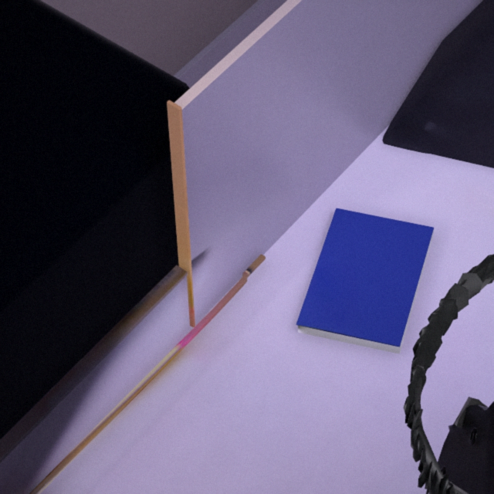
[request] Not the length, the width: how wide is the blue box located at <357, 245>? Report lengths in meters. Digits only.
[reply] 0.063
